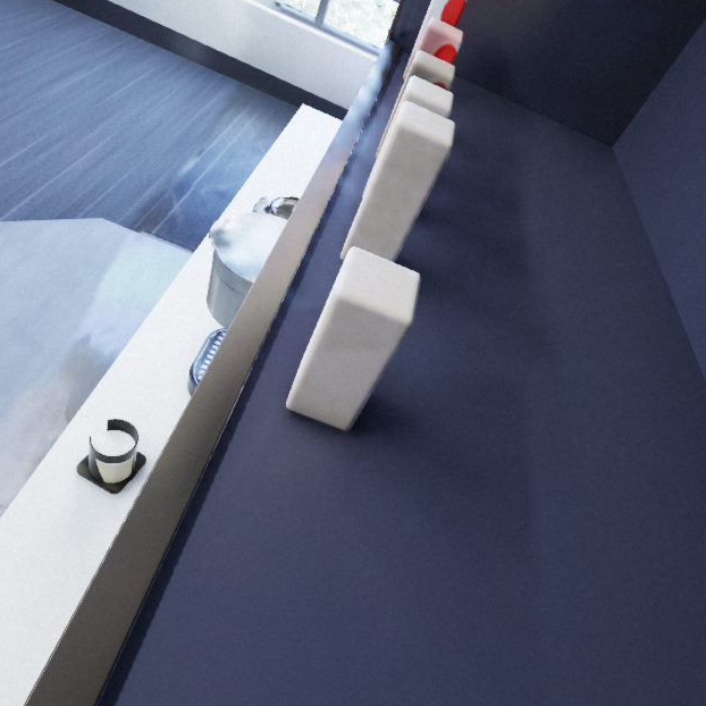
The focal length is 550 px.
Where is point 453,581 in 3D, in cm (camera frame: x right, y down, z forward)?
(4.3, 9.8, 23.6)

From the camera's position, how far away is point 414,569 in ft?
0.767

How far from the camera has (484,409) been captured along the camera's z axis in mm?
315

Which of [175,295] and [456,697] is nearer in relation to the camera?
[456,697]

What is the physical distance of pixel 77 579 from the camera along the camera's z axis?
2.476 ft

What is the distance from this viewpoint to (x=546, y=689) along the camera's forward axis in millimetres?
219

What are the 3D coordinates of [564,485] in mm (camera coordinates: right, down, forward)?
(114, 71, 297)

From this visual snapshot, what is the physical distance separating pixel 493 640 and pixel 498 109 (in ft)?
2.093

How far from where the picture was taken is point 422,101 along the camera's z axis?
0.366 metres

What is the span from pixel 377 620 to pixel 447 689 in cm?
3.5

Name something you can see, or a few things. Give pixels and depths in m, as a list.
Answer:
- white box (358, 330): 0.222 m
- black holder (85, 470): 0.850 m

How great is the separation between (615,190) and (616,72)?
16.9 centimetres

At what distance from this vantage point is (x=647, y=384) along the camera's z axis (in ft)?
1.280

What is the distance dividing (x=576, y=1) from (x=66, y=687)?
78.3cm

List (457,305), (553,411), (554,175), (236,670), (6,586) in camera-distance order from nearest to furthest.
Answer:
1. (236,670)
2. (553,411)
3. (457,305)
4. (554,175)
5. (6,586)

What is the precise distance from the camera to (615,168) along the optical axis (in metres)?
0.691

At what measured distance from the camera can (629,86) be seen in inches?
27.32

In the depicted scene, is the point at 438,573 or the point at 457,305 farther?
the point at 457,305
